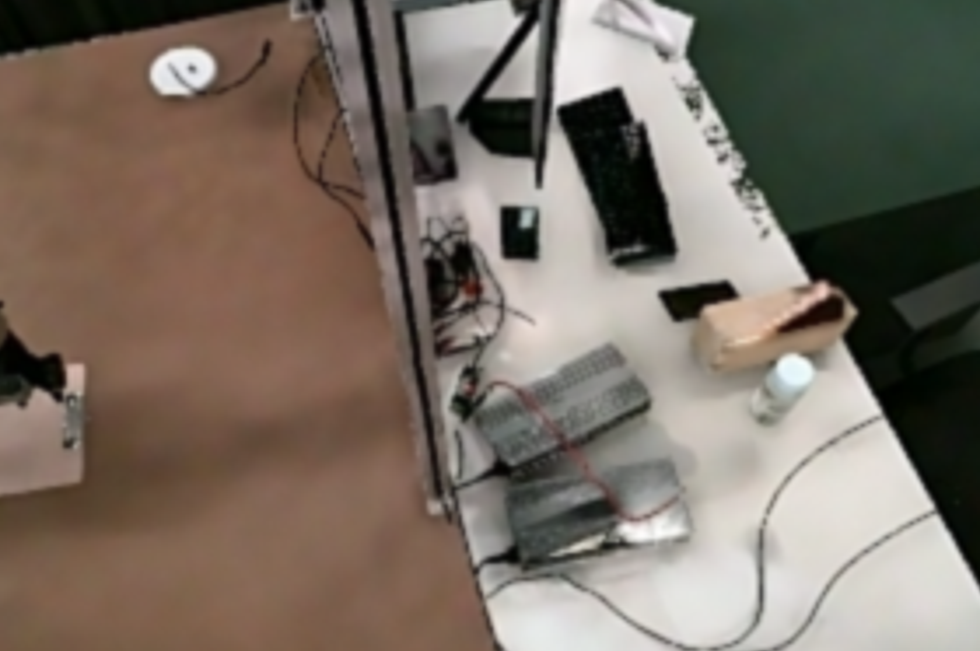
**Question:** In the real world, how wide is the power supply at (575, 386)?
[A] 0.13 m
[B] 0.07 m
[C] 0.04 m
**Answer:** A

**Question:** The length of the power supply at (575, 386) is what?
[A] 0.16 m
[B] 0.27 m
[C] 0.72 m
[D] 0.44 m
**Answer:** B

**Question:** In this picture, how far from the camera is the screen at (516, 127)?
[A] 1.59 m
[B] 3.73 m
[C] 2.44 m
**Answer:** A

